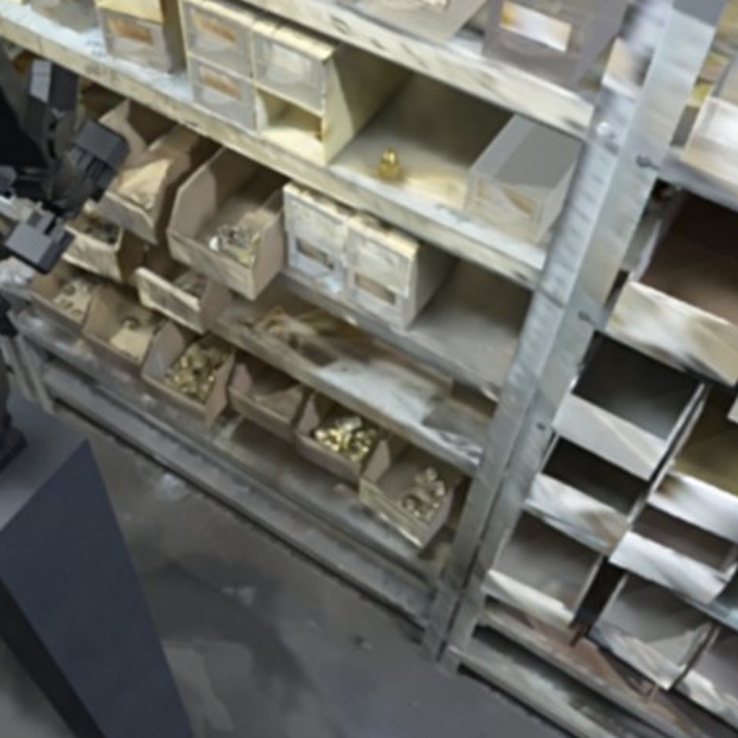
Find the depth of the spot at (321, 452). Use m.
1.49 m
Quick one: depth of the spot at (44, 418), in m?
0.91 m
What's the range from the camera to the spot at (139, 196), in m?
1.27 m
